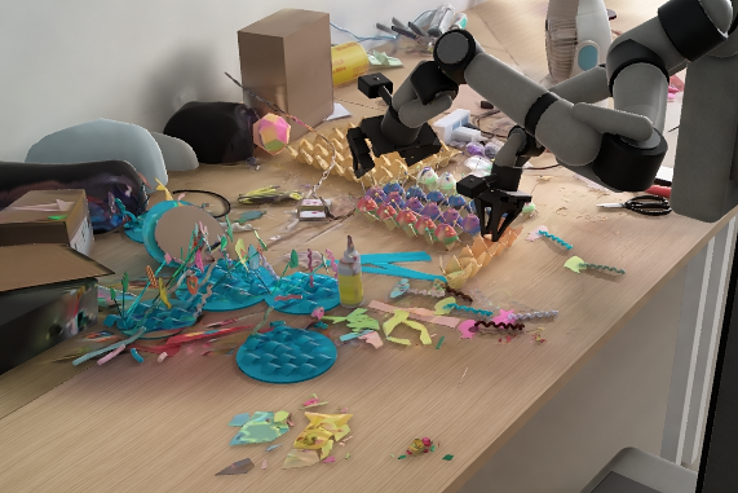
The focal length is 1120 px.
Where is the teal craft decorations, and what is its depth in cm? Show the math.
Position in the image: (319, 285)
Edges: (291, 314), (296, 252)
Apparent size = sqrt((296 - 291)^2 + (314 - 252)^2) = 62 px
Actual size ≈ 11.2 cm
Depth = focal length * actual size / apparent size = 1120 * 11.2 / 62 = 202.3 cm
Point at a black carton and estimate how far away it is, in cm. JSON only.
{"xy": [3, 330], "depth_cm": 172.6}
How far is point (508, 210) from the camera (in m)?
2.075
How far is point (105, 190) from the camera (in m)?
2.156
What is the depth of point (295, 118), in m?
2.504
